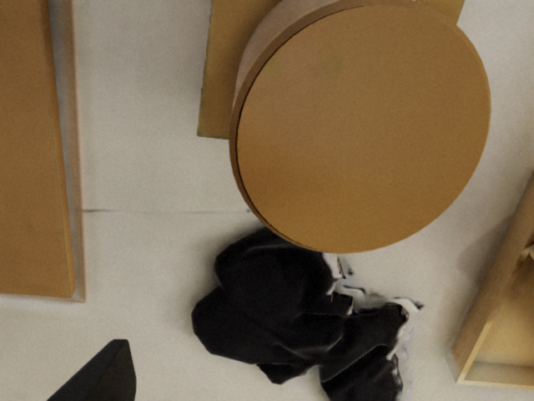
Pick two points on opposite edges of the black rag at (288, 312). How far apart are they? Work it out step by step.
True size: about 12.5 cm
Opposite edges: (217, 286), (395, 351)
Size in the image = sqrt((395 - 217)^2 + (351 - 286)^2) = 189 px
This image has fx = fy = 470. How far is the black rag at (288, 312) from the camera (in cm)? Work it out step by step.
Depth = focal length * true size / size in the image = 470 * 12.5 / 189 = 31.1 cm
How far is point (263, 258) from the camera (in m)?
0.277
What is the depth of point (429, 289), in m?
0.304
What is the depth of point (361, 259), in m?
0.291
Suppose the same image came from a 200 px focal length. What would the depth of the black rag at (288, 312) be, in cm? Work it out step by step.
Depth = focal length * true size / size in the image = 200 * 12.5 / 189 = 13.2 cm
